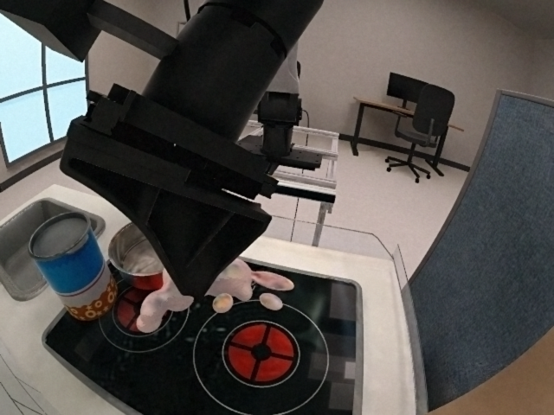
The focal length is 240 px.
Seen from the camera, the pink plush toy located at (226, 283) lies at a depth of 5.9 inches.
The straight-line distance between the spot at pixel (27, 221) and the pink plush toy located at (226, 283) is 18.0 inches.
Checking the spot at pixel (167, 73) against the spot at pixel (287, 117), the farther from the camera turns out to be the spot at pixel (287, 117).
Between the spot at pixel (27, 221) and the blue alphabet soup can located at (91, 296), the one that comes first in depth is the blue alphabet soup can located at (91, 296).
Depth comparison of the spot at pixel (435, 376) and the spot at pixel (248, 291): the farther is the spot at pixel (435, 376).
